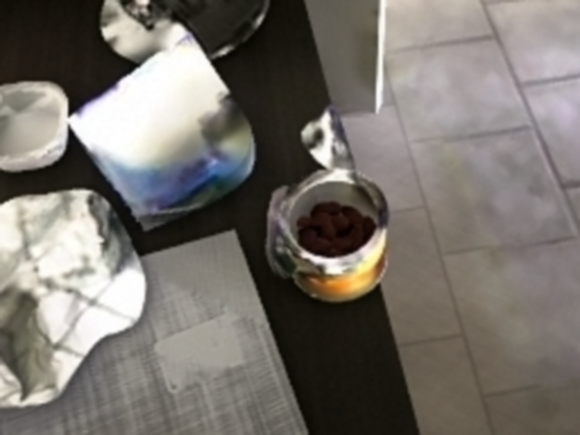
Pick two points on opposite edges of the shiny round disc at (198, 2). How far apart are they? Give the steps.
Physical span ≈ 18.0 cm
Edges: (104, 6), (269, 0)
Span in pixels = √((269 − 104)² + (6 − 0)²) = 165 px
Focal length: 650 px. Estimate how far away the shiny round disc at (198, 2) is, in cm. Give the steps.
Depth = focal length × physical span / span in pixels = 650 × 18.0 / 165 = 70.9 cm
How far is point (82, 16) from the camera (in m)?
0.719
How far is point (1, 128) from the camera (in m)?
0.640
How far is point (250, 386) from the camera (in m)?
0.486
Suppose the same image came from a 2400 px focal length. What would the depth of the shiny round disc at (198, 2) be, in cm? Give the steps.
Depth = focal length × physical span / span in pixels = 2400 × 18.0 / 165 = 261.8 cm
